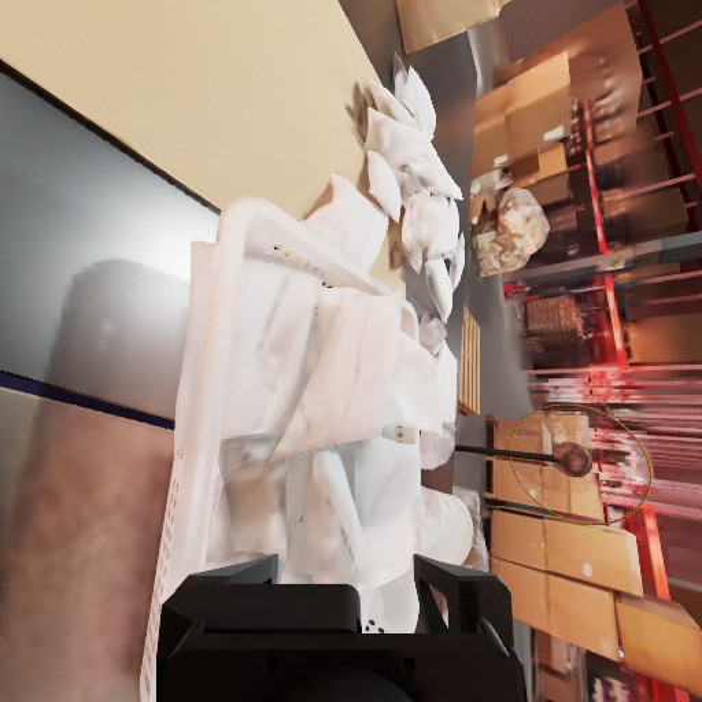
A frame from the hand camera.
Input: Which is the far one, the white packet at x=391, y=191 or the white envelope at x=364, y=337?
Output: the white packet
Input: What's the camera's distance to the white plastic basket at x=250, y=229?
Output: around 227mm
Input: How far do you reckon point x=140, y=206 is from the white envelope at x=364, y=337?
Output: around 221mm
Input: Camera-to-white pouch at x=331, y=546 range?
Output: around 214mm
